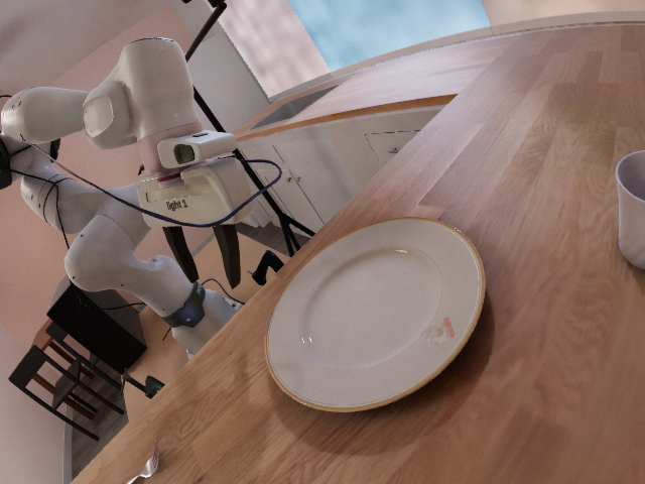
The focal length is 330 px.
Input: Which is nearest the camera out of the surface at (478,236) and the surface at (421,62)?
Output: the surface at (478,236)
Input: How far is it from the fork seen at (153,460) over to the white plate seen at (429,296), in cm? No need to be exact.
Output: 40 cm
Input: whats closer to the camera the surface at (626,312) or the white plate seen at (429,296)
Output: the surface at (626,312)
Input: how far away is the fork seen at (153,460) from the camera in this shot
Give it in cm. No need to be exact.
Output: 32 cm
